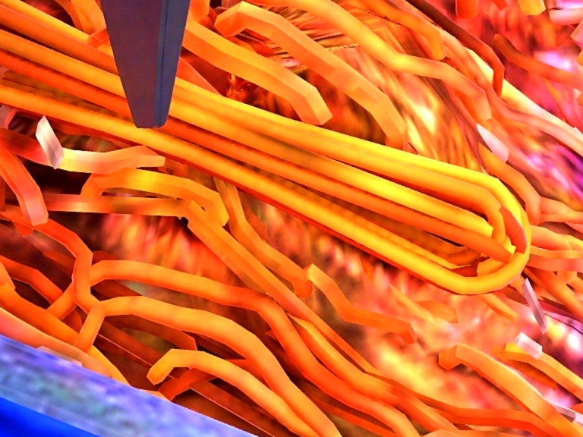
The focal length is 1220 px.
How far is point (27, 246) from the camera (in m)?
0.355
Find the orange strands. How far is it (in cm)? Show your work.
Position in the image: (45, 320)
Edge pixels: (263, 430), (306, 321)
Size in the image = sqrt((306 - 263)**2 + (430 - 321)**2) = 117 px
True size ~ 3.3 cm
Depth = focal length * true size / size in the image = 1220 * 3.3 / 117 = 34.4 cm
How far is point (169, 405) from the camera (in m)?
0.273
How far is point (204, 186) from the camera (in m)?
0.351
